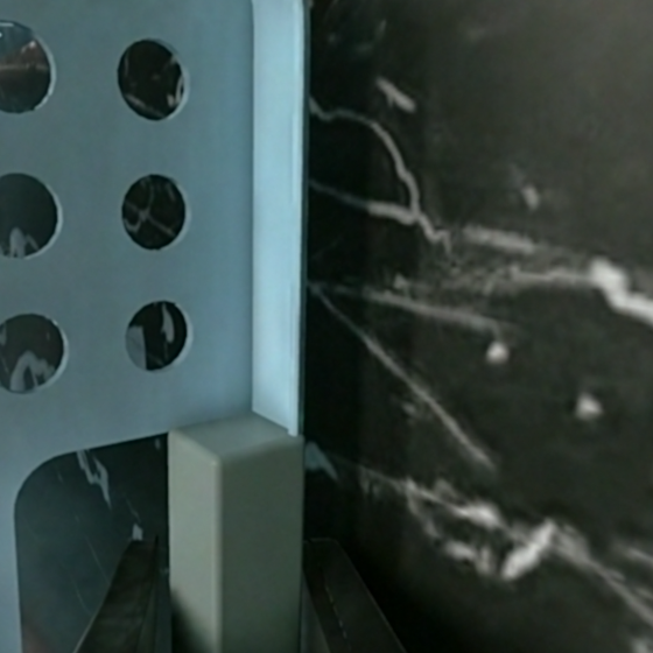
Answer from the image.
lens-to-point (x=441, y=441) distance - 8.9 cm
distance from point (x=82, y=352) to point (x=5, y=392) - 0.9 cm
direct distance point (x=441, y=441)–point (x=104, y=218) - 5.2 cm
